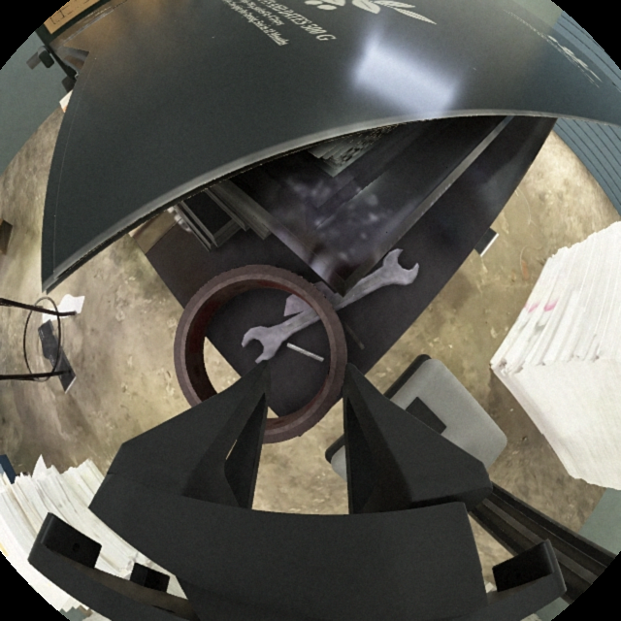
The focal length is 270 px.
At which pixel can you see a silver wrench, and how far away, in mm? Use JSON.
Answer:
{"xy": [372, 281], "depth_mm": 161}

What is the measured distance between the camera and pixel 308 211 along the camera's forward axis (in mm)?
83

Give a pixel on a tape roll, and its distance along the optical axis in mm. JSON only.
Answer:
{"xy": [301, 419], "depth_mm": 128}

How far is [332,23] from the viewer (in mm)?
81

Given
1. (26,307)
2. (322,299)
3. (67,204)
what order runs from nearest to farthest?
(67,204), (322,299), (26,307)

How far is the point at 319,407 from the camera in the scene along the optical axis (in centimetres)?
12.8

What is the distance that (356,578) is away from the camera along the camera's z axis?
0.026 meters

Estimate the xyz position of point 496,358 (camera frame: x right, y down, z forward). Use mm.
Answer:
(743, 192, 895)

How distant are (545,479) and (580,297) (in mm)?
959

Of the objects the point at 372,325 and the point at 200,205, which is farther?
the point at 372,325

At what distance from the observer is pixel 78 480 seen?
0.696m

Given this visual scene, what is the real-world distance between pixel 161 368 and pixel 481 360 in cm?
126.4

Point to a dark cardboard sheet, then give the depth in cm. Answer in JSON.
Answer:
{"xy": [49, 246], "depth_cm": 6.3}

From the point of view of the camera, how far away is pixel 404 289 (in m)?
0.165

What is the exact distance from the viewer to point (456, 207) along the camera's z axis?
0.577 ft

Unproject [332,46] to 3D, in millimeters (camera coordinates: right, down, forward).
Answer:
(9, -113, 76)

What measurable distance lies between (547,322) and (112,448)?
184.6 centimetres

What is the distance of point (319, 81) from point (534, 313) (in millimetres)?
1176

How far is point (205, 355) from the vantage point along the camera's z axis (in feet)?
3.071

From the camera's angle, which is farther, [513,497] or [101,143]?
[513,497]
